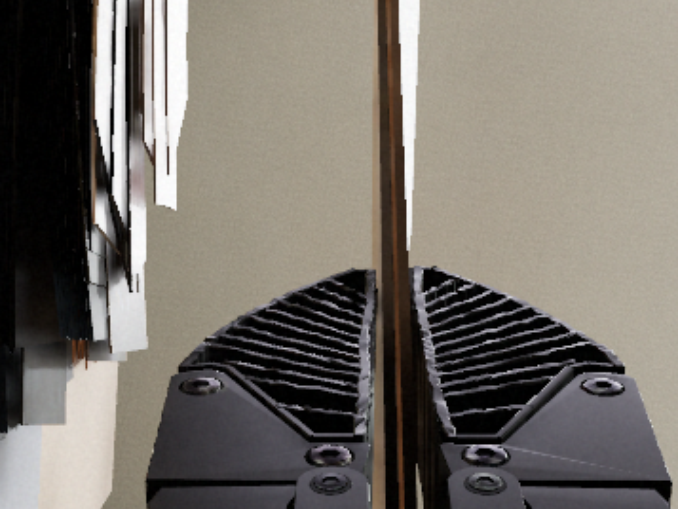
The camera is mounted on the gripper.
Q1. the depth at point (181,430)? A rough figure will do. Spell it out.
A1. Fifteen centimetres

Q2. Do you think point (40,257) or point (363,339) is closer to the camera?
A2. Point (363,339)

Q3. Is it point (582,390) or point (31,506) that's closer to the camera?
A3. Point (582,390)

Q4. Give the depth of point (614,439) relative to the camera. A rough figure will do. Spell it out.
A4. Fourteen centimetres

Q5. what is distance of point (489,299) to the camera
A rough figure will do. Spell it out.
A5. Nineteen centimetres

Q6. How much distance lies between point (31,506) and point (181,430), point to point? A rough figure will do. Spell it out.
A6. One hundred fourteen centimetres

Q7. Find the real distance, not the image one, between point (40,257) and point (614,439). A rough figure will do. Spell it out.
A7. Sixty-seven centimetres

